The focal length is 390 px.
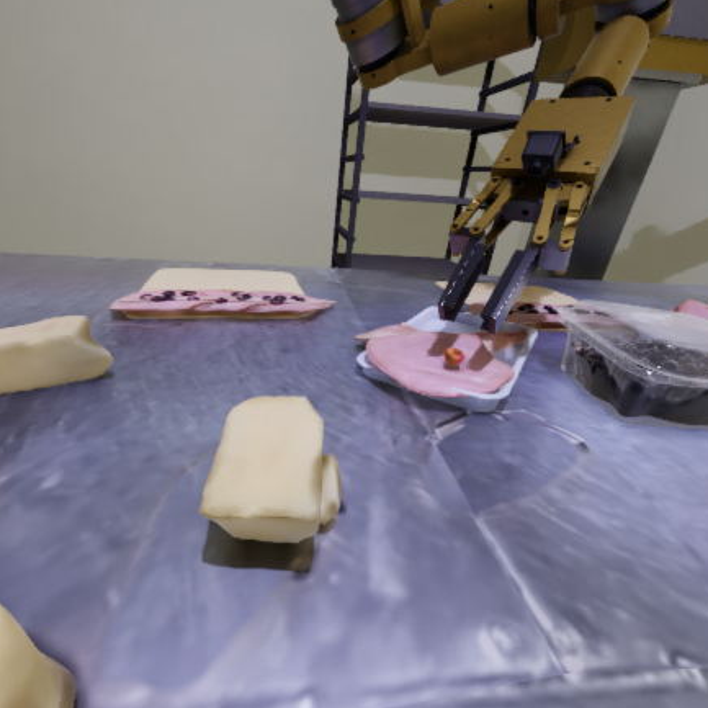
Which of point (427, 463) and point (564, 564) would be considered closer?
point (564, 564)

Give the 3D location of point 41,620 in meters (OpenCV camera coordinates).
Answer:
(-0.119, 0.102, 0.126)

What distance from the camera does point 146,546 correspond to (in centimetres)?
16.1

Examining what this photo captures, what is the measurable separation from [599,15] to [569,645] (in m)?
0.562

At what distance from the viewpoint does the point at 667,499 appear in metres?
0.245

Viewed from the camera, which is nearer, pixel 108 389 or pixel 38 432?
pixel 38 432

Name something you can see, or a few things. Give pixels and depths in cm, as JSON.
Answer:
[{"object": "white foam tray", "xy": [489, 399], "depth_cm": 30.3}]

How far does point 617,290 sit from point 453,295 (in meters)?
0.629

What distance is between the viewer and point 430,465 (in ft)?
0.804

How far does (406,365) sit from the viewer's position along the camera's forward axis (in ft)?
1.099

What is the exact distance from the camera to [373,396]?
12.51 inches

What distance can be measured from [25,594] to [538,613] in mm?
210

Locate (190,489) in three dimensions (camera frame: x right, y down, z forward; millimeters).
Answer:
(-91, 76, 197)

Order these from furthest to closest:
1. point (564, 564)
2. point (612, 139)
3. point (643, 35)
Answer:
point (643, 35) > point (612, 139) > point (564, 564)

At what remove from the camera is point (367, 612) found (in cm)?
15.0

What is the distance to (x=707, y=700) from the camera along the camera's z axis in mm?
142

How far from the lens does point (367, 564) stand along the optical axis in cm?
17.1

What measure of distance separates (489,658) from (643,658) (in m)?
0.061
